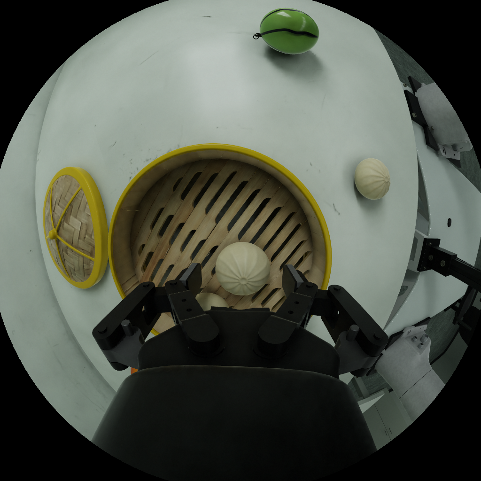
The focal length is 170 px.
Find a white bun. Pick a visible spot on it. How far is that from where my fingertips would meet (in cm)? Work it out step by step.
Where the fingertips would meet: at (241, 273), depth ≈ 15.3 cm
White bun: at (239, 277), depth ≈ 13.7 cm
Forward = object depth - fingertip depth = 13.7 - 15.3 = -1.6 cm
Right of the fingertips ≈ -0.2 cm
Down from the fingertips ≈ 0.0 cm
Straight-line distance = √(forward² + right² + down²) = √((-1.6)² + (-0.2)² + 0.0²) = 1.6 cm
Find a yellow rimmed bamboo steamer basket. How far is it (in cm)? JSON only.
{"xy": [124, 236], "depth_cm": 16.2}
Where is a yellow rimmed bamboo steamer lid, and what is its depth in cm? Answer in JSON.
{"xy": [68, 217], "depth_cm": 16.8}
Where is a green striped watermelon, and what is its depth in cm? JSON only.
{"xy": [281, 49], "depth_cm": 11.5}
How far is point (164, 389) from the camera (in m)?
0.020
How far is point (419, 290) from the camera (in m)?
0.234
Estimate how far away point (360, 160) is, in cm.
16.9
